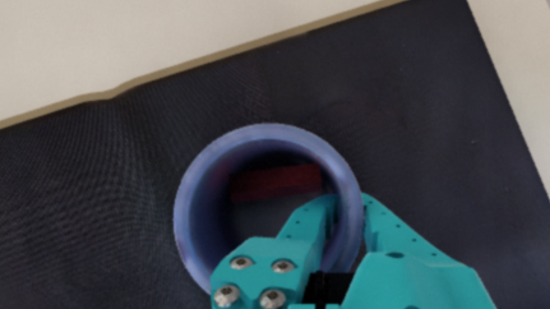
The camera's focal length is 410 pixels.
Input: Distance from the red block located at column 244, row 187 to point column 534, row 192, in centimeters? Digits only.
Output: 15.9
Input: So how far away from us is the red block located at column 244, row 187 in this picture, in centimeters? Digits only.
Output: 19.5
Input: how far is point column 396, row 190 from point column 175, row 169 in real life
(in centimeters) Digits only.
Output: 12.4
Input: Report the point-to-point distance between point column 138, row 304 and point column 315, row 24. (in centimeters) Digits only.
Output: 18.5
